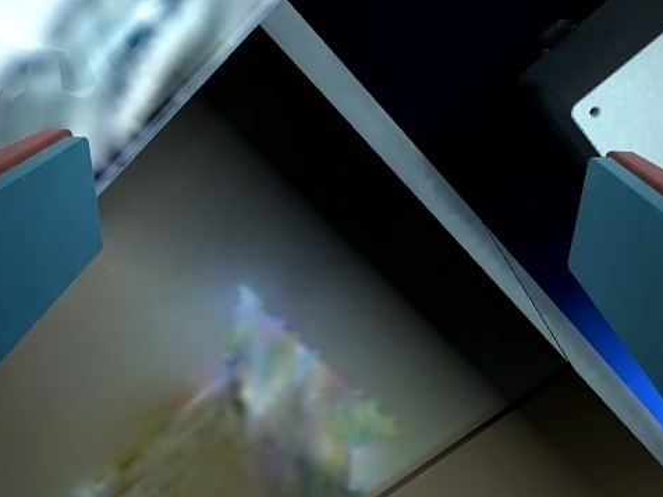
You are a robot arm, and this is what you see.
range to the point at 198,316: 0.664m.
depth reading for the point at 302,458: 0.747m.
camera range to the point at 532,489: 0.773m.
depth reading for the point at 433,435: 0.735m.
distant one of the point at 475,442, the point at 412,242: The point at 475,442.
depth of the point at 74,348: 0.679m.
